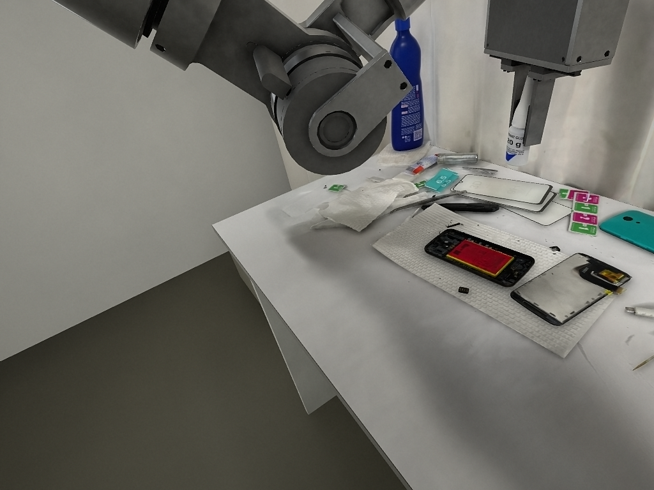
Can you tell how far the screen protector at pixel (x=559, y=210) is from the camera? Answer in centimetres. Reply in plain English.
The depth is 57.7 cm.
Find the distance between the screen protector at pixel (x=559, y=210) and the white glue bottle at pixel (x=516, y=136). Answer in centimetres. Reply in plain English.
Estimated: 20.4 cm.
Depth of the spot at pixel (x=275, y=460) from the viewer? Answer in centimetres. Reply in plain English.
107.6 cm from the camera.
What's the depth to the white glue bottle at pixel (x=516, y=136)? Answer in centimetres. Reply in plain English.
It's 44.9 cm away.
